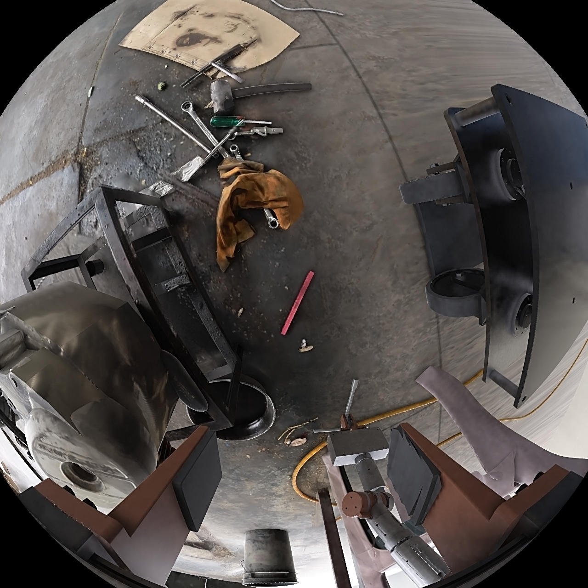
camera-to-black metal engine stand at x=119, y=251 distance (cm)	24
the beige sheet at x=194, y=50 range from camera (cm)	33
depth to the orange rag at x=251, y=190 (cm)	45
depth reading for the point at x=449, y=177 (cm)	32
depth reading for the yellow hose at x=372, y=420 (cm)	67
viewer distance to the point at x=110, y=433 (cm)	11
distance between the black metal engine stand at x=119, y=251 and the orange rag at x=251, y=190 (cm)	29
